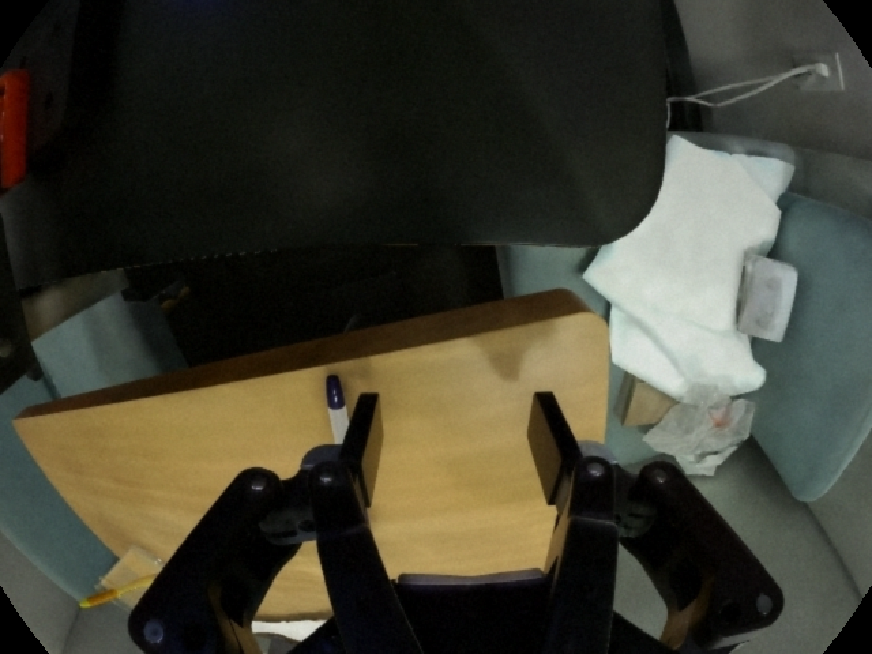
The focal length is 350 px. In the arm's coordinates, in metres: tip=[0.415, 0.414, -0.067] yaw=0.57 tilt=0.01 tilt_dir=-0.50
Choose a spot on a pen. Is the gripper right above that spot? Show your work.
Pen: at (333, 384)
Spot straight below the gripper: (453, 380)
Gap right in the picture: about -0.050 m
Gap up in the picture: about 0.001 m
Picture right, in the arm's axes = (cos(yaw), sin(yaw)) = (cos(0.57), sin(0.57)) = (0.842, 0.540)
Picture up, in the arm's axes = (-sin(yaw), cos(yaw)) = (-0.540, 0.842)
Move = gap right * picture right + gap up * picture up = -0.050 * (0.842, 0.540) + 0.001 * (-0.540, 0.842) = (-0.043, -0.026) m
Target = tip + move = (0.415, 0.414) + (-0.043, -0.026) = (0.372, 0.388) m
Length of the move = sqrt((-0.043)^2 + (-0.026)^2) = 0.050 m
Lined up (within 0.02 m)? 0.050 >= 0.02, so no
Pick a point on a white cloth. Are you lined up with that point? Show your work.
White cloth: at (656, 315)
Spot straight below the gripper: (453, 380)
Gap right in the picture: about 0.292 m
Gap up in the picture: about -0.069 m (as if seen from straight overhead; perspective puts the point's pixel above the landing spot)
Picture right, in the arm's axes = (cos(yaw), sin(yaw)) = (cos(0.57), sin(0.57)) = (0.842, 0.540)
Picture up, in the arm's axes = (-sin(yaw), cos(yaw)) = (-0.540, 0.842)
Move = gap right * picture right + gap up * picture up = 0.292 * (0.842, 0.540) + (-0.069) * (-0.540, 0.842) = (0.283, 0.100) m
Target = tip + move = (0.415, 0.414) + (0.283, 0.100) = (0.698, 0.514) m
Length of the move = sqrt(0.283^2 + 0.100^2) = 0.300 m
Lined up (within 0.02 m)? 0.300 >= 0.02, so no
